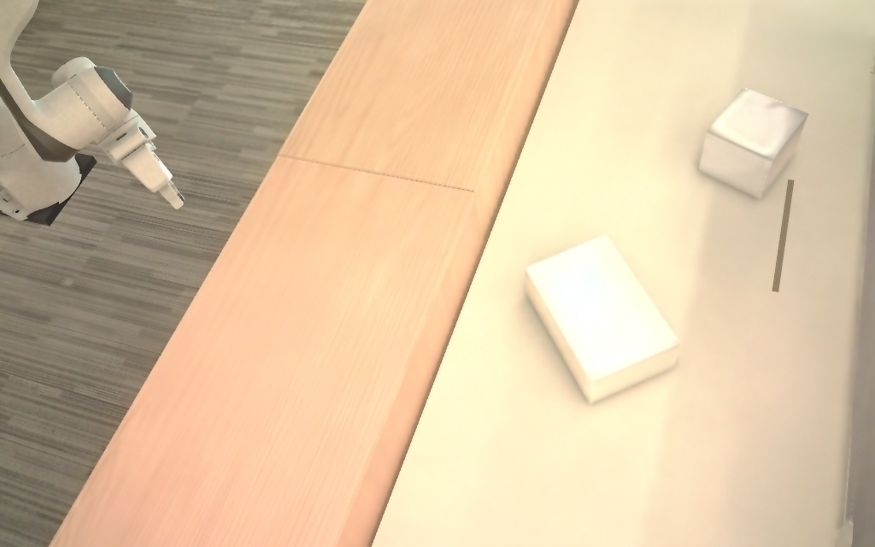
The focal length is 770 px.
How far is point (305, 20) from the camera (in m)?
3.18
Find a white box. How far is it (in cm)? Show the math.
Pixel: (584, 310)
Edge pixels: (565, 251), (639, 381)
Span in the image = √((639 - 565)² + (381 - 251)²) = 150 px
Physical span ≈ 26.1 cm
Distance from the camera = focal length · physical span / span in the image = 770 · 26.1 / 150 = 134.0 cm
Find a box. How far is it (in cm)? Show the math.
Pixel: (744, 127)
Edge pixels: (730, 185), (770, 98)
Span in the image = √((770 - 730)² + (185 - 98)²) = 96 px
Physical span ≈ 17.8 cm
Distance from the camera = focal length · physical span / span in the image = 770 · 17.8 / 96 = 142.8 cm
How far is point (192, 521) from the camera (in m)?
1.12
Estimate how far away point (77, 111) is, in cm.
121.8
